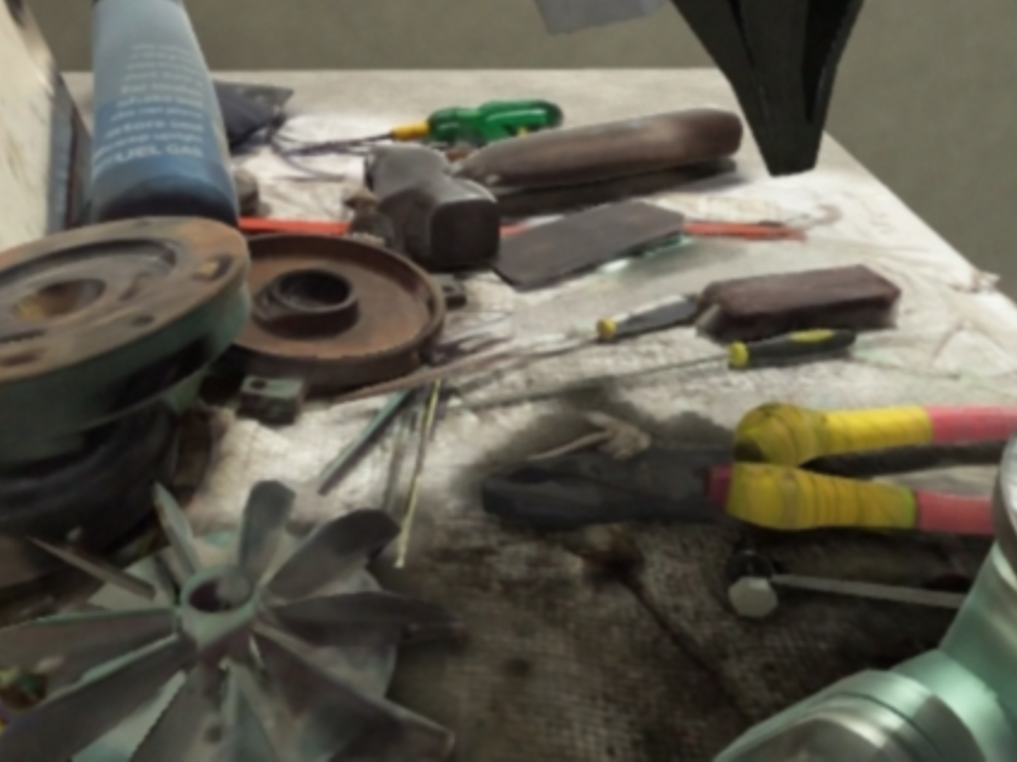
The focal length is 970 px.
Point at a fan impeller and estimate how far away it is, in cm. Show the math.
Location: (186, 618)
Edge pixels: (39, 620), (463, 620)
Span in the image = 463 − 39 = 424 px
Actual span ≈ 10.2 cm
Distance from the camera = focal length × actual span ÷ span in the image = 970 × 10.2 ÷ 424 = 23.3 cm
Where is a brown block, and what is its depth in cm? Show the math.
Location: (840, 289)
Edge pixels: (697, 314), (901, 290)
Span in the image = √((901 − 697)² + (314 − 290)²) = 205 px
Actual span ≈ 8.2 cm
Distance from the camera = focal length × actual span ÷ span in the image = 970 × 8.2 ÷ 205 = 38.8 cm
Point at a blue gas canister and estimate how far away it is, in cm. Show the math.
Location: (147, 104)
Edge pixels: (93, 100), (216, 100)
Span in the image = 216 − 93 = 123 px
Actual span ≈ 5.9 cm
Distance from the camera = focal length × actual span ÷ span in the image = 970 × 5.9 ÷ 123 = 46.5 cm
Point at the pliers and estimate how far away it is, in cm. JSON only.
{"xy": [760, 438], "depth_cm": 29.1}
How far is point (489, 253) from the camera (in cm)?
43.7
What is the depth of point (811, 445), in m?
0.29
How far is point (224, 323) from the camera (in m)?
0.29
